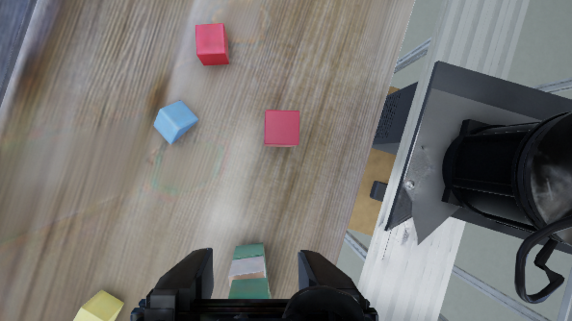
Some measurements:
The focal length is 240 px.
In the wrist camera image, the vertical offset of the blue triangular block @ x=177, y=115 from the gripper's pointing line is 11.0 centimeters up.
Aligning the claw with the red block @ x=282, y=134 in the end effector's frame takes 2.2 centimeters to the right and 8.6 centimeters up.
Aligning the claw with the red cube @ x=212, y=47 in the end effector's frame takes 4.3 centimeters to the left and 17.4 centimeters up.
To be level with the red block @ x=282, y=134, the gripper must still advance 5.1 centimeters.
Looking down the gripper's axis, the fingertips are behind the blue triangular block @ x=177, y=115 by 10.0 centimeters.
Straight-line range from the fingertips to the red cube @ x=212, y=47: 19.7 centimeters.
